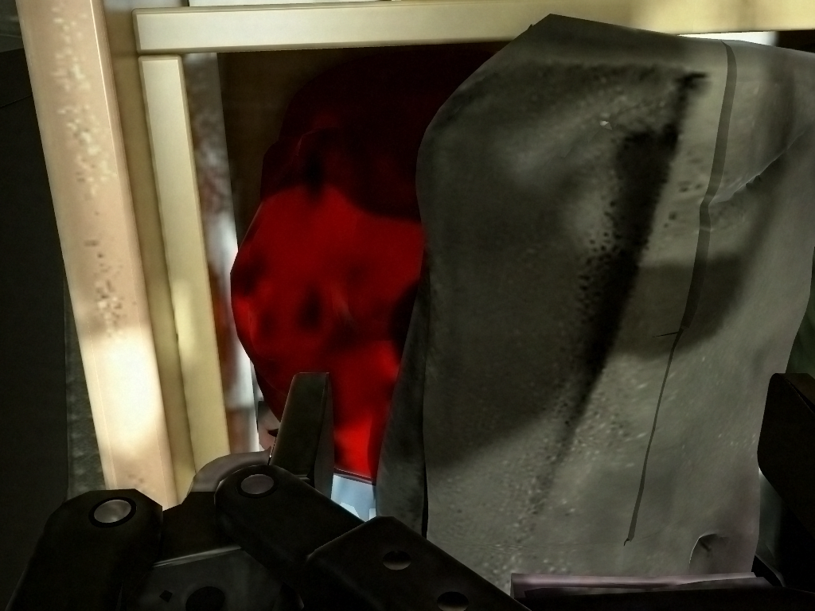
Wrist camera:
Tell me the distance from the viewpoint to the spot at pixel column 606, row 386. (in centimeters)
23.7
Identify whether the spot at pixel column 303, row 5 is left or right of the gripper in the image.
left
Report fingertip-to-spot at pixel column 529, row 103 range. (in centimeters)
7.5
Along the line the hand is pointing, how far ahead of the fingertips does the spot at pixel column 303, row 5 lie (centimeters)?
7.9
